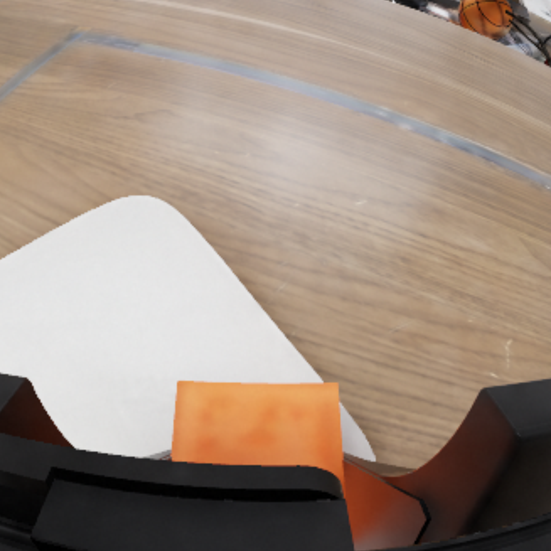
What depth does the camera see the spot at (155, 106) at? (in cm)
29.7 centimeters.
Tell me the distance between the camera and the spot at (368, 130). (in cm)
30.6 centimeters.
Let me know whether the spot at (235, 135) is farther from the camera than 60 centimeters. Write 1 for yes and 0 for no.
0
Compute the depth of the spot at (378, 209) in camera coordinates. (in cm)
26.6 centimeters.
Is the spot at (440, 341) nearer than 50 centimeters to the camera or not? Write 1 for yes and 0 for no.
1
Range to the spot at (479, 204)? (in cm)
28.0 centimeters.
